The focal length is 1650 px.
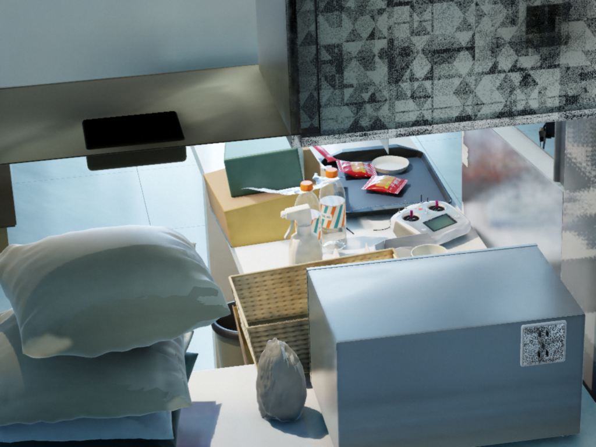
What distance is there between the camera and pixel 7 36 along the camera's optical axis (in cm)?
300.6

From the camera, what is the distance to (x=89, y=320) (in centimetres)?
287.4

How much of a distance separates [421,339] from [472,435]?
25.1 cm

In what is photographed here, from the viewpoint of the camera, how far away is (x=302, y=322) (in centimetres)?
352.5

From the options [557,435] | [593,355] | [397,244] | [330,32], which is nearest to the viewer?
[330,32]

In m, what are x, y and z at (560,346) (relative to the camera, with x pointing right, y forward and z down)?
(0.490, 3.068, 0.228)

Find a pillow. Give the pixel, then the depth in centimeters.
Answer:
(126, 281), 290.6 centimeters

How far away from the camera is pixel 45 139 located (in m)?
2.81

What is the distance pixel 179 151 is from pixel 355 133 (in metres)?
0.30

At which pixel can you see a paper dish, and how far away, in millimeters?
(390, 162), 4623 millimeters

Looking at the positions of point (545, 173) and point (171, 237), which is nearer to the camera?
point (171, 237)

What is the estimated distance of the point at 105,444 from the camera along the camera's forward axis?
312.8 cm

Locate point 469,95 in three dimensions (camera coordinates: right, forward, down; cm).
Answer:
(29.3, 281.2, -21.8)

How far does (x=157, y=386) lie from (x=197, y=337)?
2.54 metres

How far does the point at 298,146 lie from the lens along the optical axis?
9.192 feet

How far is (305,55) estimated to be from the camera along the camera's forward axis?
276.2cm

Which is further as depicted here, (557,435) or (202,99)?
(557,435)

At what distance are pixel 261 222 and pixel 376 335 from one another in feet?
3.52

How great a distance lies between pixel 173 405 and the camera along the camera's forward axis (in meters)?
2.96
